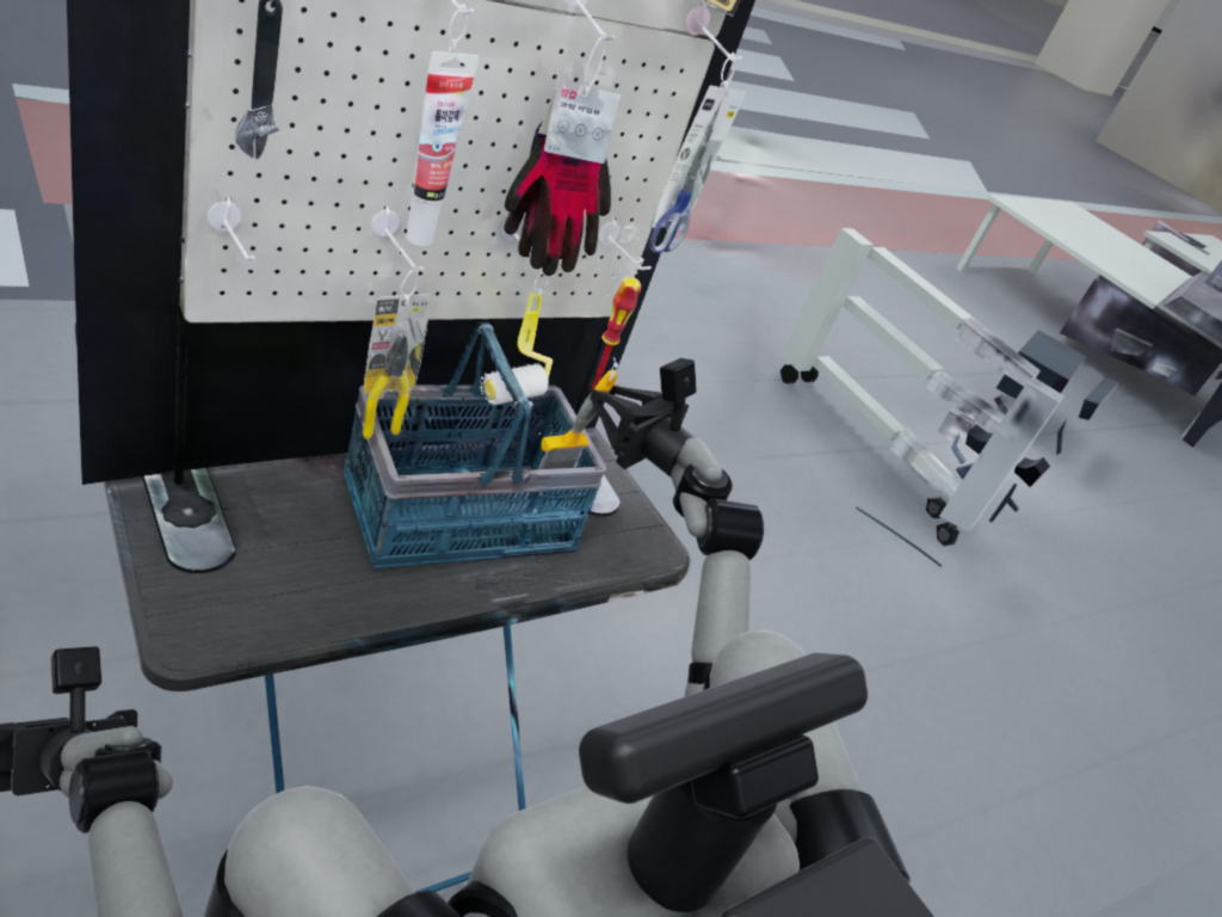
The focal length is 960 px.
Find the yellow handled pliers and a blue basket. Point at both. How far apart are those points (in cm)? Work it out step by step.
Yellow handled pliers: at (394, 320), depth ≈ 111.8 cm
Blue basket: at (438, 491), depth ≈ 119.7 cm
Gap across the image ≈ 20.6 cm
Depth gap = 119.7 − 111.8 = 7.9 cm
Total distance = √(gap across the image² + depth gap²) = √(20.6² + 7.9²) = 22.1 cm
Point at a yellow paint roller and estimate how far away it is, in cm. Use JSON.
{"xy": [534, 380], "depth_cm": 125.8}
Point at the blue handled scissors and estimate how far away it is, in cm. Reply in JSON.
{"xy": [696, 170], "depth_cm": 118.2}
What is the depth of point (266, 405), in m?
1.267
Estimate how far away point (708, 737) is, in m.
0.475
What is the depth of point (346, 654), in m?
1.138
